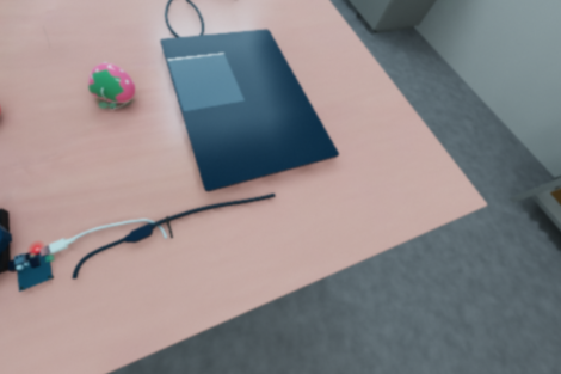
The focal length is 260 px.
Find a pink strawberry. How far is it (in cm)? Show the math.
Location: (116, 83)
Edge pixels: (109, 63), (113, 109)
Size in pixels = sqrt((113 - 109)^2 + (109 - 63)^2) = 46 px
True size: about 7.5 cm
Depth = focal length * true size / size in pixels = 260 * 7.5 / 46 = 42.4 cm
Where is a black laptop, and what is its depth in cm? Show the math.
Location: (238, 104)
Edge pixels: (182, 118), (299, 82)
Size in pixels = sqrt((299 - 182)^2 + (118 - 82)^2) = 122 px
True size: about 23.6 cm
Depth = focal length * true size / size in pixels = 260 * 23.6 / 122 = 50.3 cm
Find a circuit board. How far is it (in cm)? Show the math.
Location: (38, 263)
Edge pixels: (35, 241), (51, 279)
Size in pixels = sqrt((51 - 35)^2 + (279 - 241)^2) = 41 px
True size: about 5.2 cm
Depth = focal length * true size / size in pixels = 260 * 5.2 / 41 = 33.0 cm
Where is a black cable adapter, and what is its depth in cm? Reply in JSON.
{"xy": [147, 233], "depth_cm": 35.3}
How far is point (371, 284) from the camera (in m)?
1.12
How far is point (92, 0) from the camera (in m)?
0.57
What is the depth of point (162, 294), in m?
0.33
